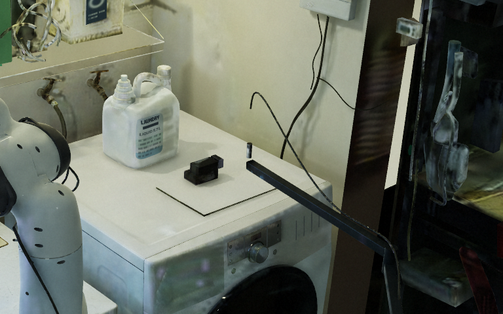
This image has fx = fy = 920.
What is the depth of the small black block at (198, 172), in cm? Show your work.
Actual size ≈ 11.8 cm
Edges: (184, 177), (223, 164)
Size in pixels = √((223 − 184)² + (177 − 164)²) = 41 px
Distance from the camera = focal length × actual size / size in pixels = 920 × 11.8 / 41 = 264.8 cm
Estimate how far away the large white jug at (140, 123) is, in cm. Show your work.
Actual size ≈ 27.4 cm
Edges: (140, 73), (140, 168)
Size in pixels = 168 − 73 = 95 px
Distance from the camera = focal length × actual size / size in pixels = 920 × 27.4 / 95 = 265.3 cm
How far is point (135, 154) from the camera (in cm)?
261.8
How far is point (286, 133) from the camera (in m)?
2.887
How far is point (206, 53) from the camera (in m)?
3.043
